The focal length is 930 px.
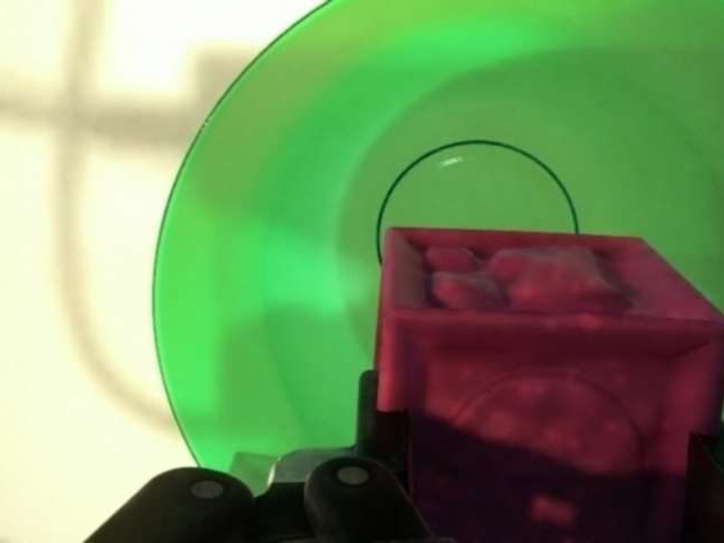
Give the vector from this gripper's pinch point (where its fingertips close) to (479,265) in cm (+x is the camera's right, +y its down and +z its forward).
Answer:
(-0.7, -2.9, 0.6)

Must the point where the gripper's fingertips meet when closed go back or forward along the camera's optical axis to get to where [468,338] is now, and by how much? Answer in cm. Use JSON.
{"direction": "back", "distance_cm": 2.6}

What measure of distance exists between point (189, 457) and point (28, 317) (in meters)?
0.07

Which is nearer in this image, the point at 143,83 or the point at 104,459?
the point at 143,83

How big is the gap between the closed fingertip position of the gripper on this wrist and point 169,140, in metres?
0.15

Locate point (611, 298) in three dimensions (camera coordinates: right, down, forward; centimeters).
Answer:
(4.2, 0.4, 15.6)

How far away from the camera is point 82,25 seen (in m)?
0.26

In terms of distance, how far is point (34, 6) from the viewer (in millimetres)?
262

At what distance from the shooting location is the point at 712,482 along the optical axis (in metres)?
0.14

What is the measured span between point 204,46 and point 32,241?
79 mm

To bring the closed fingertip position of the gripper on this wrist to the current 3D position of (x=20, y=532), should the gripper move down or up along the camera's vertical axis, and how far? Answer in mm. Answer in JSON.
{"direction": "down", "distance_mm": 58}

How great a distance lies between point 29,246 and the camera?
0.28 m

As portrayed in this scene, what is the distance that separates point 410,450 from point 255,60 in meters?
0.09

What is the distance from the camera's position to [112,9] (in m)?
0.26

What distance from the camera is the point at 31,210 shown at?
0.28 m

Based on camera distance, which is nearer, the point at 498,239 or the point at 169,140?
the point at 498,239

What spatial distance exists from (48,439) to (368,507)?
209 millimetres

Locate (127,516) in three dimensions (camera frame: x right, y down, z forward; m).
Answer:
(-0.027, 0.029, 0.107)

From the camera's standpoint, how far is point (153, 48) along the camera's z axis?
264 millimetres

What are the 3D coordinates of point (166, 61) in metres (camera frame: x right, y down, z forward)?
(-0.056, -0.060, 0.265)

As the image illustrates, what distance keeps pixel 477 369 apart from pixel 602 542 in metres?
0.04

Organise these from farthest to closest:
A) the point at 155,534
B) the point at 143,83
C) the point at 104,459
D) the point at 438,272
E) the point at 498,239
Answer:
the point at 104,459 > the point at 143,83 > the point at 498,239 > the point at 438,272 > the point at 155,534

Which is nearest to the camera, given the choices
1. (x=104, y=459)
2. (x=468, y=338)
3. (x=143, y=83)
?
(x=468, y=338)

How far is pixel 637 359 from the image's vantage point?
146 millimetres

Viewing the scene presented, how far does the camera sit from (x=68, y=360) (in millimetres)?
288

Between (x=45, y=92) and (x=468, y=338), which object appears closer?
(x=468, y=338)

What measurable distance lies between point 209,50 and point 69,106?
45mm
